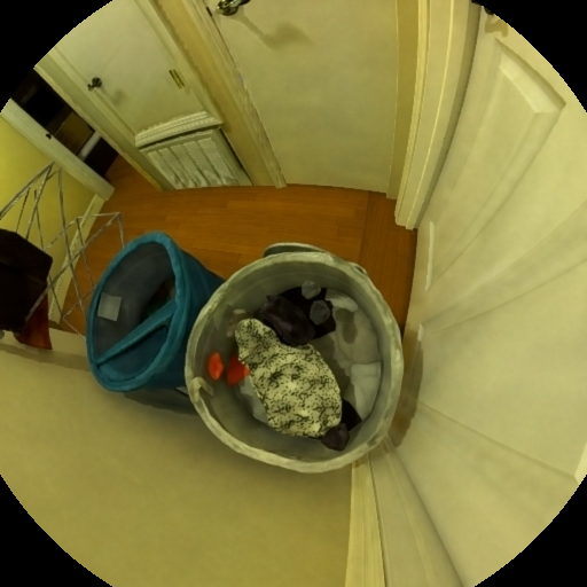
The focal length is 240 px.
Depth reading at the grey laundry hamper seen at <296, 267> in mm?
531
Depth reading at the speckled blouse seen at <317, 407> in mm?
421
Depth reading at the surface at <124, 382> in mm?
457
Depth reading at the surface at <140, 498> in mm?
203
